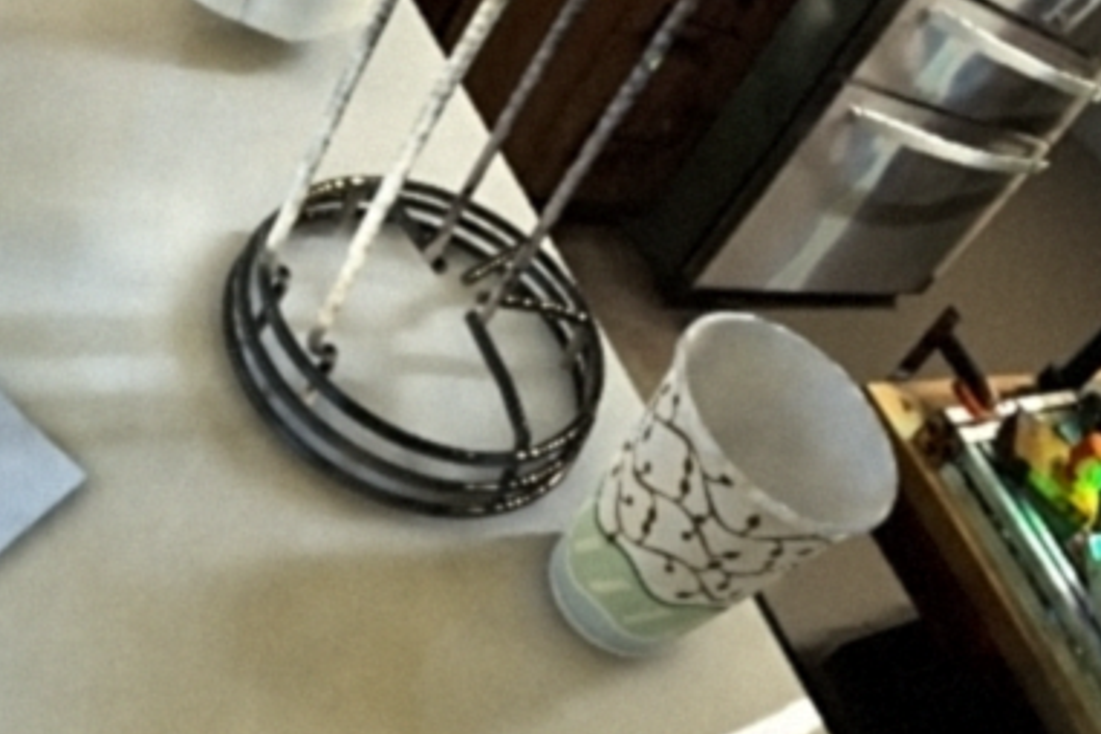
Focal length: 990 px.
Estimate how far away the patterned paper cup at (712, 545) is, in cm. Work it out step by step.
Physical size: about 12.5 cm
Endpoints: (648, 653), (826, 355)
Apparent size = sqrt((826 - 648)^2 + (653 - 355)^2) = 347 px
Distance = focal length * physical size / apparent size = 990 * 12.5 / 347 = 35.7 cm
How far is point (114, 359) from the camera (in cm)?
33.8
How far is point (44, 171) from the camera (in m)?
0.39
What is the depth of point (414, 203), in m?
0.46
